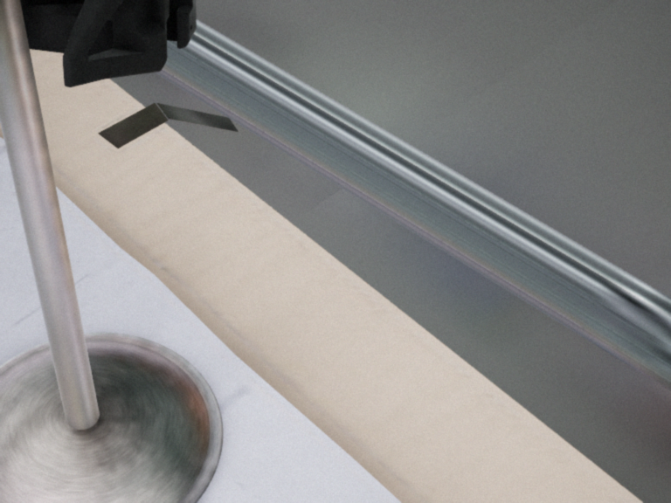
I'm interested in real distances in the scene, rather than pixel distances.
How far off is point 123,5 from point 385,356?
1.006 feet

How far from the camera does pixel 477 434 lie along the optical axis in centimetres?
86.7

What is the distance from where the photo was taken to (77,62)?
25.08 inches

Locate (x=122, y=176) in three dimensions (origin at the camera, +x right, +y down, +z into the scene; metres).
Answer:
(-0.138, -0.049, 1.001)

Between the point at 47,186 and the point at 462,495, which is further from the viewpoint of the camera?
the point at 462,495

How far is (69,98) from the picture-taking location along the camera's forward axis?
105.1 cm

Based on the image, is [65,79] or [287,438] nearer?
[65,79]

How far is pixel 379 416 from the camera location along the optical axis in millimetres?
875

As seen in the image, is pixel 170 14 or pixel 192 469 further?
pixel 192 469

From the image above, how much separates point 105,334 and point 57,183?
0.494ft

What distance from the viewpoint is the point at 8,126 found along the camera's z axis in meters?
0.653

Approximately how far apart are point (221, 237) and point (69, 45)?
13.49 inches

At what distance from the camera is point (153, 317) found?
899 millimetres

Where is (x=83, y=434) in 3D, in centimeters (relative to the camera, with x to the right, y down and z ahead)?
(-13.4, 9.7, 81.9)

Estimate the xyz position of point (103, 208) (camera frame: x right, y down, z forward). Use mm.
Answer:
(-148, -28, 983)

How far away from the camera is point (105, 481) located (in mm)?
804

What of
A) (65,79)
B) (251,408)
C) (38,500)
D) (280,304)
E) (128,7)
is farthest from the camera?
(280,304)

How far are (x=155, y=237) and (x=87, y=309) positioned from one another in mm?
83

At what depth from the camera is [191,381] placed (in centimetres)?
86.3

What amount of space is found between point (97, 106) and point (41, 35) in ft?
1.091

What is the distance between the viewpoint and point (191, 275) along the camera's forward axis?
3.102 ft

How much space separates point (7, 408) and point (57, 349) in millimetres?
85

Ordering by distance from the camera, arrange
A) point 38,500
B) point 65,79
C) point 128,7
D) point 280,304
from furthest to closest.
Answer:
1. point 280,304
2. point 38,500
3. point 128,7
4. point 65,79
